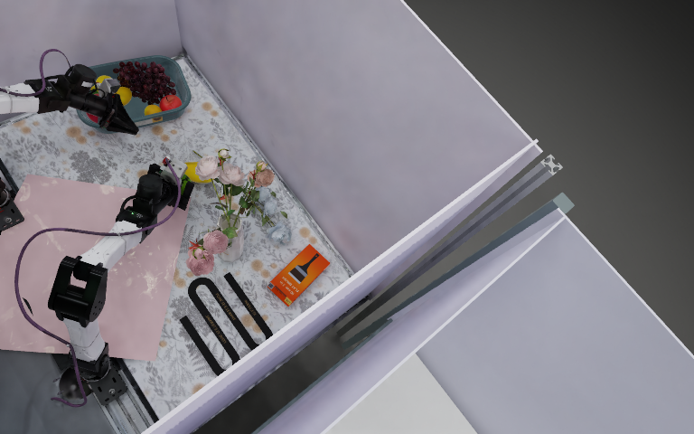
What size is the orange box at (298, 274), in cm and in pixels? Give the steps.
Actual span ~ 19.9 cm
Endpoints: (277, 296), (319, 254)
Span in pixels = sqrt((319 - 277)**2 + (296 - 254)**2) = 59 px
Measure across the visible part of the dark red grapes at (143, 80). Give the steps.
Actual span ~ 14.1 cm
Endpoints: (130, 90), (163, 67)
Span in pixels = sqrt((163 - 130)**2 + (90 - 67)**2) = 40 px
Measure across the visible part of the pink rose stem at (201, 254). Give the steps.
Actual span ~ 10.9 cm
Endpoints: (190, 269), (221, 229)
Span in pixels = sqrt((221 - 190)**2 + (269 - 229)**2) = 51 px
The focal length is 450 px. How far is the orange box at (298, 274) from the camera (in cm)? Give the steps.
Distance from the camera = focal length * actual span / span in pixels = 450 * 19.9 / 59 = 151.8 cm
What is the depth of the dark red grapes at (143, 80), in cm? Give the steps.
Distance from the camera = focal length * actual span / span in pixels = 450 * 14.1 / 40 = 158.6 cm
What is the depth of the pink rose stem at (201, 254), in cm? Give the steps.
Distance from the camera = focal length * actual span / span in pixels = 450 * 10.9 / 51 = 96.2 cm
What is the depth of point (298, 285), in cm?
146.8
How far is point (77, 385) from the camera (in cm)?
130.9
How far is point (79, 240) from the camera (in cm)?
139.4
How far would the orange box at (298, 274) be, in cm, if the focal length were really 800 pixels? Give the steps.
Distance from the camera = focal length * actual span / span in pixels = 800 * 19.9 / 59 = 269.8 cm
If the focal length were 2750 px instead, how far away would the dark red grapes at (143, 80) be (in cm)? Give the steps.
Distance from the camera = focal length * actual span / span in pixels = 2750 * 14.1 / 40 = 969.4 cm
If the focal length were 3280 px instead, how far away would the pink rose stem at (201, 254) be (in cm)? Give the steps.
Distance from the camera = focal length * actual span / span in pixels = 3280 * 10.9 / 51 = 701.0 cm
